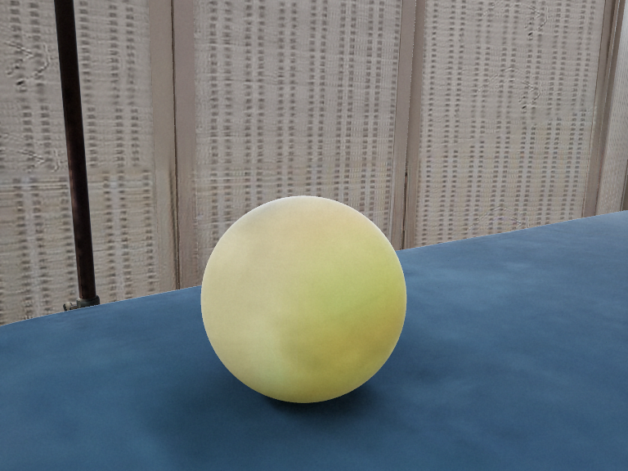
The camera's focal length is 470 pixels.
(1) How do the black tripod stand at (73, 136) and the yellow ball at (294, 280) compare, which is closer to the camera?
Solution: The yellow ball.
(2) From this photo, how wide is the yellow ball at (294, 280)?
Solution: 57 mm.
